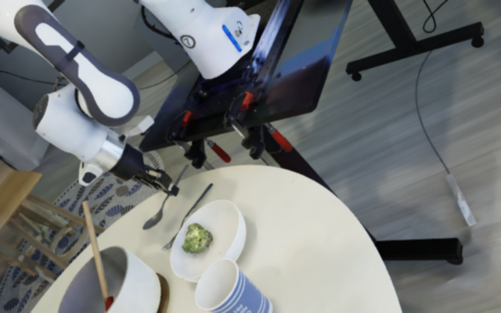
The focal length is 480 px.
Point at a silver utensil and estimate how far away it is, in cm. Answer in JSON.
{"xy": [149, 223], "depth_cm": 111.1}
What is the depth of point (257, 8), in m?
1.431
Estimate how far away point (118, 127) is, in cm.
107.2
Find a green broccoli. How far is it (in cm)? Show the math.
Location: (199, 242)
Edge pixels: (186, 252), (204, 228)
Size in the image = √((204 − 186)² + (252 − 228)²) = 30 px
Actual size ≈ 6.1 cm
Distance from the camera = focal length × actual size / size in the image = 480 × 6.1 / 30 = 97.6 cm
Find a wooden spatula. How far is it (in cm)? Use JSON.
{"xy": [102, 278], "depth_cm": 100.1}
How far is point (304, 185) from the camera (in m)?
0.953
